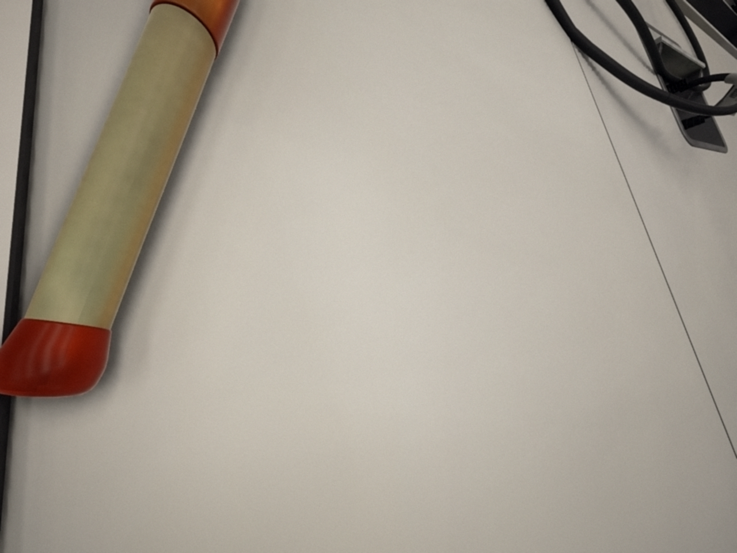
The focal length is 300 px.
Along the viewing direction, how far away is pixel (335,345)? I need it in centimetres. No need to be exact. Reply in plain English.
Answer:
From the lens, pixel (335,345) is about 8 centimetres away.
is pixel (376,9) behind pixel (610,117) depth-wise
Answer:
no
Who is nearer to the camera, pixel (669,265) or pixel (329,322)? Reply in plain English.
Answer:
Weighing pixel (669,265) against pixel (329,322) for camera distance, the nearer is pixel (329,322).
does pixel (83,245) sit further than 13 centimetres away from the lens
Answer:
no
What's the depth of pixel (688,436) in this frame? I need it in centimetres. No need to be exact. Reply in plain English.
Answer:
From where the picture was taken, pixel (688,436) is about 16 centimetres away.
